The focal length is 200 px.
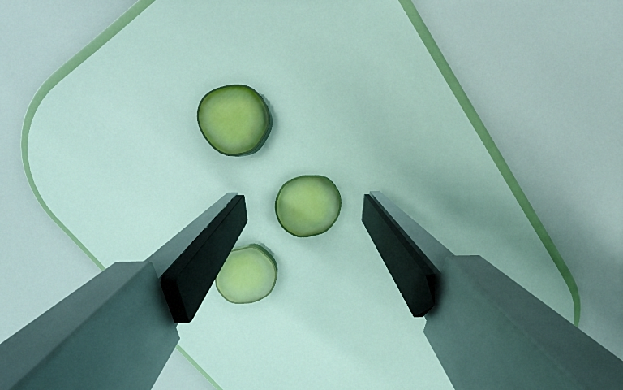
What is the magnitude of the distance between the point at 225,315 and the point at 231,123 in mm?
100

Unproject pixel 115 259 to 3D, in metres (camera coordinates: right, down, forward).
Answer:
(-0.101, 0.033, 0.101)

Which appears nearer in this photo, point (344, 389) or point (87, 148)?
point (87, 148)

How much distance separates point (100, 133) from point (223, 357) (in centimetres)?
13.2

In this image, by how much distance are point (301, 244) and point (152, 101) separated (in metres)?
0.100

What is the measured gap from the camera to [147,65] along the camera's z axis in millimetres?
91

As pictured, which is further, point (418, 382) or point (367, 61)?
point (418, 382)

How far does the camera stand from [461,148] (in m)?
0.100

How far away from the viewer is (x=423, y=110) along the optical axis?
0.097 meters

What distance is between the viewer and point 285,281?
0.105 m

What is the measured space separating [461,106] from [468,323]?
10.4 cm

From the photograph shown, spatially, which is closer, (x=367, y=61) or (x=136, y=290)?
(x=136, y=290)

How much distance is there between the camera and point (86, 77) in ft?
0.297

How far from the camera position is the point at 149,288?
3.5 cm

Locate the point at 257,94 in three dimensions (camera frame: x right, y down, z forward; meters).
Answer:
(-0.024, -0.045, 0.089)

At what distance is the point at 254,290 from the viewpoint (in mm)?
100

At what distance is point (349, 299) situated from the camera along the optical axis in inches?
4.24

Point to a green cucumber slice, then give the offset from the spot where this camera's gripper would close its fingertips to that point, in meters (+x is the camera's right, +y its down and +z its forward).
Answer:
(310, 194), offset (0.002, -0.005, 0.014)
